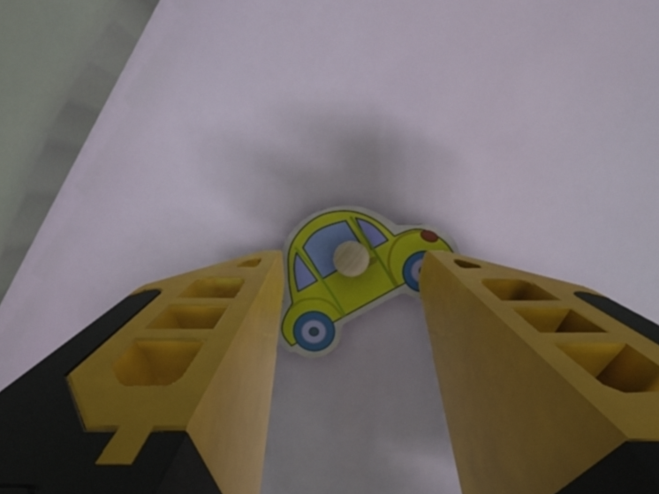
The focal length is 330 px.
The point at (322, 116): still ahead of the fingertips after they advance 10 cm in the direction they face? Return JSON.
Answer: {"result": false}
would 10 cm of forward travel leave the gripper short of the point at (420, 82)
Return JSON.
Answer: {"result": false}
Sideways distance, fingertips to the point at (322, 116) (centimeters)? Return JSON. Use signs: + is right.
Answer: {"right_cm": -0.8}
Left or right of the gripper: the point at (420, 82)? Return JSON.
Answer: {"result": "right"}
